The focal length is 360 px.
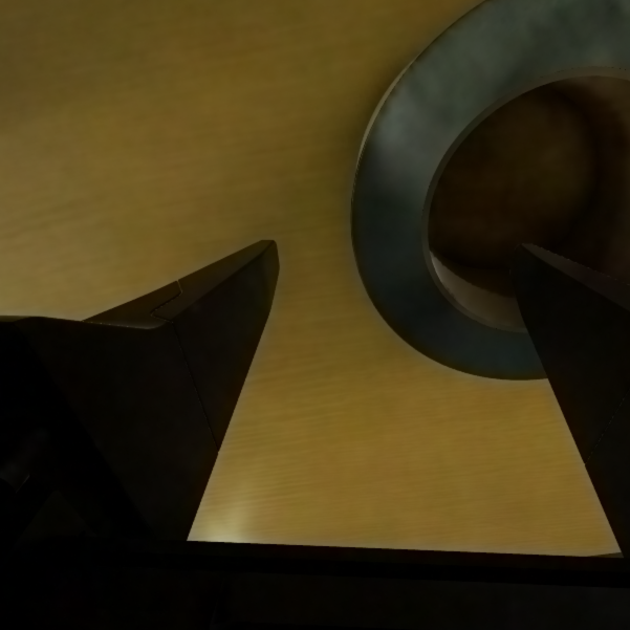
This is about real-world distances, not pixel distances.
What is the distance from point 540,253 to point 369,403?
14.4 cm

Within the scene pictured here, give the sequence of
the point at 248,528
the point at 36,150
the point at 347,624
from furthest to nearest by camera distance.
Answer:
the point at 248,528 → the point at 36,150 → the point at 347,624

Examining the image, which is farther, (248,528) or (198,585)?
(248,528)

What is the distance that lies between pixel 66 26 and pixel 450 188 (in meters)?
0.156

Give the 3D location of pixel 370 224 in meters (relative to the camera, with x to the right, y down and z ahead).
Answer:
(0.019, -0.029, 0.108)

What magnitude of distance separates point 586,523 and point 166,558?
1.018 feet

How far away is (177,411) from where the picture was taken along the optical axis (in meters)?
0.071

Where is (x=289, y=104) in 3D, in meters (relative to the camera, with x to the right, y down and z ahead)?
(-0.008, -0.084, 0.136)

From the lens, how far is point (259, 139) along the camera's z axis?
5.73 inches

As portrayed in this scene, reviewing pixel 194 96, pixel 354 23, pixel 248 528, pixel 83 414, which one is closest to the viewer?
pixel 83 414

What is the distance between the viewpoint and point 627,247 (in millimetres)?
112

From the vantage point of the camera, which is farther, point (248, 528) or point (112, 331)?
point (248, 528)

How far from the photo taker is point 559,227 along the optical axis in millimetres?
144

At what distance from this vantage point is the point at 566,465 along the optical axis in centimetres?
22.0

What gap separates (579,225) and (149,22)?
0.186 metres

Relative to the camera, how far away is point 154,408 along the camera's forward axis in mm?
65

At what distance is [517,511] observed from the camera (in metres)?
0.248

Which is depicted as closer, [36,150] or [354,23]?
[354,23]

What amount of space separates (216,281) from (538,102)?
135 millimetres

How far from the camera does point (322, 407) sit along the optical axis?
8.68 inches

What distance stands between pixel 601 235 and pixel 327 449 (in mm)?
189

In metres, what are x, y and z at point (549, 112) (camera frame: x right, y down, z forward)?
(0.092, -0.079, 0.121)

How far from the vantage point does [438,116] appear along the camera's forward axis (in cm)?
8.9
